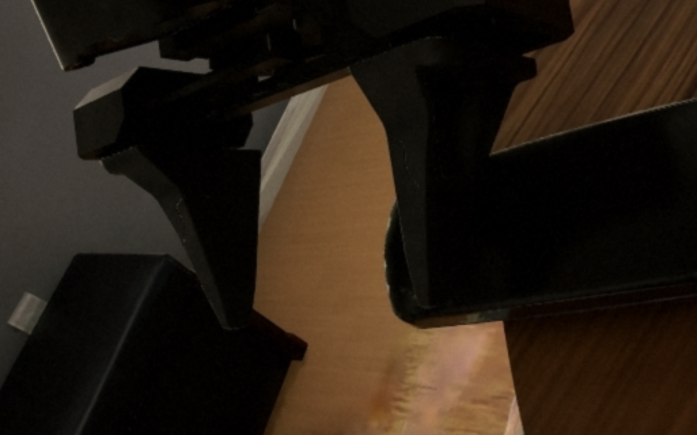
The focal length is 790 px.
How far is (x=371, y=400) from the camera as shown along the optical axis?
5.324 ft

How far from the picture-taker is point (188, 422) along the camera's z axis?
5.191ft

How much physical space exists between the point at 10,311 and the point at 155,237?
0.386m

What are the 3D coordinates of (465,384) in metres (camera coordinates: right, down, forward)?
(0.219, 0.312, 1.491)

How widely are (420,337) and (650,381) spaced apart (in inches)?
55.59

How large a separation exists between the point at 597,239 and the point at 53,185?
1765 mm

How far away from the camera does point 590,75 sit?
1.028ft

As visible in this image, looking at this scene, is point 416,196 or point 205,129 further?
point 205,129

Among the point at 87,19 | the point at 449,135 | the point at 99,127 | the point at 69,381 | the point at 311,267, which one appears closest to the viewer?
the point at 87,19

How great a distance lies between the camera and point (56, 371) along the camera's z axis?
1.585 meters

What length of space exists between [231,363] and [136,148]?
142.8cm

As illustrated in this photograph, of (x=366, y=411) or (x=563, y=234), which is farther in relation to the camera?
(x=366, y=411)

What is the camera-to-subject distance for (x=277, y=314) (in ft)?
6.460

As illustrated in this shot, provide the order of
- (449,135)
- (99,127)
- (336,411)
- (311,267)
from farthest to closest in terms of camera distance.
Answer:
(311,267)
(336,411)
(99,127)
(449,135)

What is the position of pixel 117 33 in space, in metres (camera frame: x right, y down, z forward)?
(-0.061, -0.048, 0.210)

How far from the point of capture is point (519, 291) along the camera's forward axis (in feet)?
0.812

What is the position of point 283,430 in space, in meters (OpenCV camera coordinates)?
(-0.141, 0.461, 1.744)

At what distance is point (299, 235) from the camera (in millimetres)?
2085

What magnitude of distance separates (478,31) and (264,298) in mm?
1856

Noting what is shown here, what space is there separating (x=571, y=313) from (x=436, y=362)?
4.375 ft

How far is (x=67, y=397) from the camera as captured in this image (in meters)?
1.507

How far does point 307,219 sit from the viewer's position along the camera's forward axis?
2.100 metres

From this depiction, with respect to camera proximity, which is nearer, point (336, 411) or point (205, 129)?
point (205, 129)
